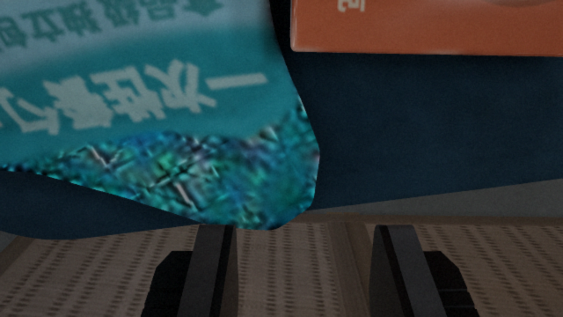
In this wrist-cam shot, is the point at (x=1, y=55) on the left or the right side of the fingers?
left
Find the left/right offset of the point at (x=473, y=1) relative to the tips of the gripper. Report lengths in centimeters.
3.9 centimeters right
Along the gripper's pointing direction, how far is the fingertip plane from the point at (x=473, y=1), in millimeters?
about 46 millimeters
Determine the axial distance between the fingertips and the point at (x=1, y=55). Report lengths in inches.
about 2.2 inches
